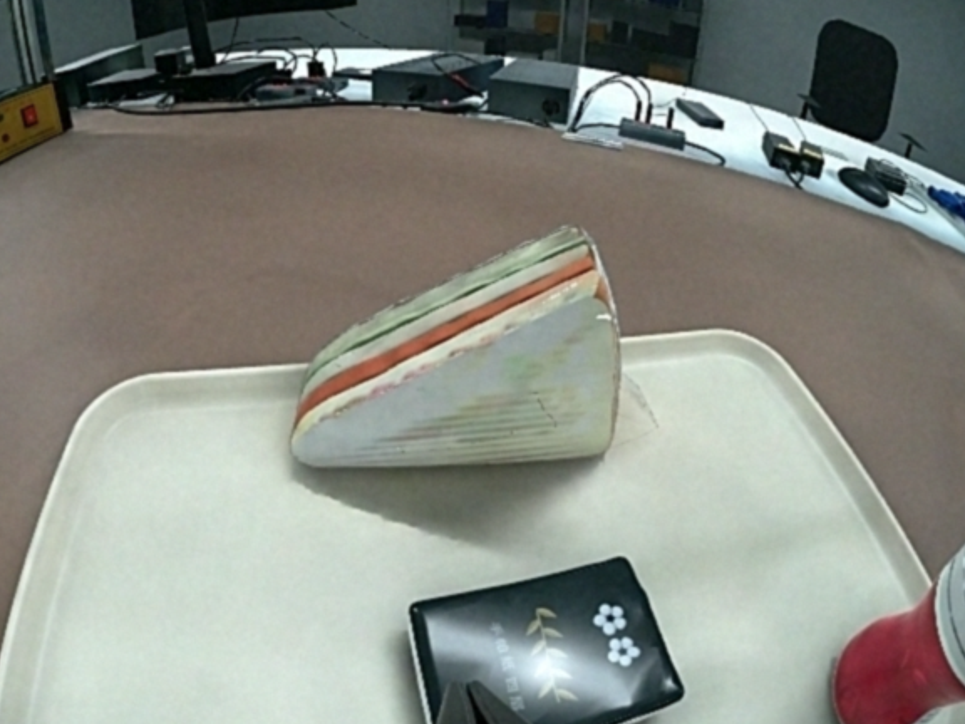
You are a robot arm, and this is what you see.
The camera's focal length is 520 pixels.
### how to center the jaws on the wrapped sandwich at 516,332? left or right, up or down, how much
Jog 19 millimetres to the right and 59 millimetres up.

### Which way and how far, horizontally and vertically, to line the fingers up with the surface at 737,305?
213 millimetres to the right and 26 millimetres up, then it's aligned.

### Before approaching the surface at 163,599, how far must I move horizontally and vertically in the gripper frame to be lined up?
To line the gripper up with the surface at 163,599 in its own frame, it should move 103 millimetres to the left and 39 millimetres down.

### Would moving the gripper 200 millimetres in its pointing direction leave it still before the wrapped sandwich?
No

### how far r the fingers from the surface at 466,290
Distance is 122 millimetres.

